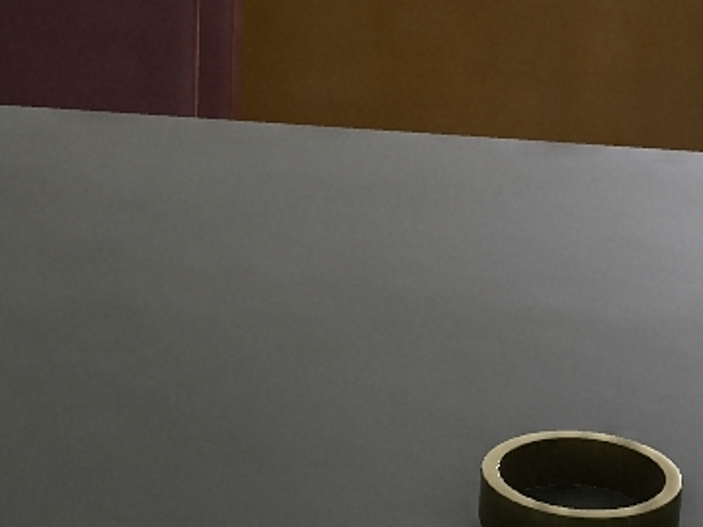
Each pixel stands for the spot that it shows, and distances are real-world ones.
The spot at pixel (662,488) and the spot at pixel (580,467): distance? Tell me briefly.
Roughly 1.4 cm.
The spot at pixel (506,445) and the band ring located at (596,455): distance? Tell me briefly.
Roughly 1.0 cm.
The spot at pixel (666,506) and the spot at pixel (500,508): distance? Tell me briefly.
Roughly 1.6 cm.
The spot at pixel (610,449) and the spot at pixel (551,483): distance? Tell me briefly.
Roughly 0.7 cm.
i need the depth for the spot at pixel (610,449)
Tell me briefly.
26.2 cm.
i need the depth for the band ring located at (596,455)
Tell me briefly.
Its depth is about 26.2 cm.
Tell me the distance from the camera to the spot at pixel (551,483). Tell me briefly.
Somewhere near 26.4 cm.
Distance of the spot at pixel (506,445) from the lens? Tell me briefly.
The spot at pixel (506,445) sits about 26.0 cm away.
